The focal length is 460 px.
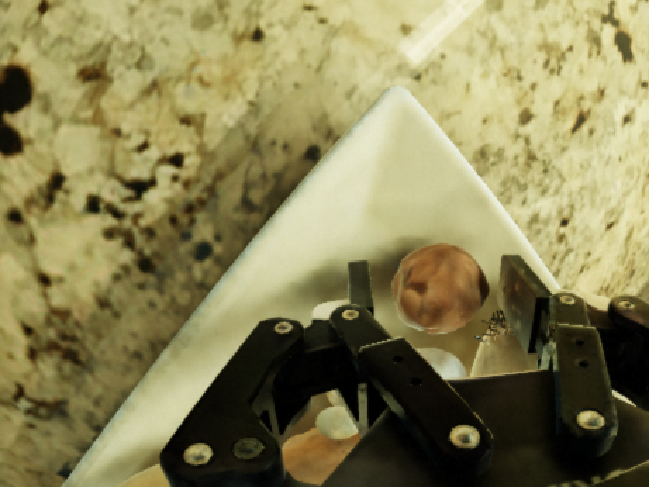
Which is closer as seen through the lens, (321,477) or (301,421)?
(321,477)

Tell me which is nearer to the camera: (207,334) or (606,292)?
(207,334)

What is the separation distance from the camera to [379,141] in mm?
139

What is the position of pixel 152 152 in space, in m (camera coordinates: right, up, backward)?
(-0.055, 0.028, -0.137)

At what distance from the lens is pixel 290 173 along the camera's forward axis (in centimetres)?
15.7

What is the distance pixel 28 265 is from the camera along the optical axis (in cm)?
13.7

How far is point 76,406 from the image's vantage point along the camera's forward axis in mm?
169

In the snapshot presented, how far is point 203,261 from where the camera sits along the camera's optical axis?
0.16 m

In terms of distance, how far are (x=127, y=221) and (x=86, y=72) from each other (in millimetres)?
51

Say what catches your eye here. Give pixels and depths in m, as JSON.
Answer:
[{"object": "shallot", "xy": [455, 290], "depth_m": 0.152}]

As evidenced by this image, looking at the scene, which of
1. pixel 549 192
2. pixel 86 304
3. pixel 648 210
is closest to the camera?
pixel 86 304

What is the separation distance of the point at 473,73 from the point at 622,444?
0.14 meters

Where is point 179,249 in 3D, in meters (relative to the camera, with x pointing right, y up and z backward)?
(-0.051, -0.002, -0.155)

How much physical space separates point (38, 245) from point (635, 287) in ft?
1.21

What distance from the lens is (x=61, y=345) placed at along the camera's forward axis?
0.15m

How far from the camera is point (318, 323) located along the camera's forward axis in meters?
0.13

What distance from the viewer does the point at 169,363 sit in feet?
0.46

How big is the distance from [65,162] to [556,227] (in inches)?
8.88
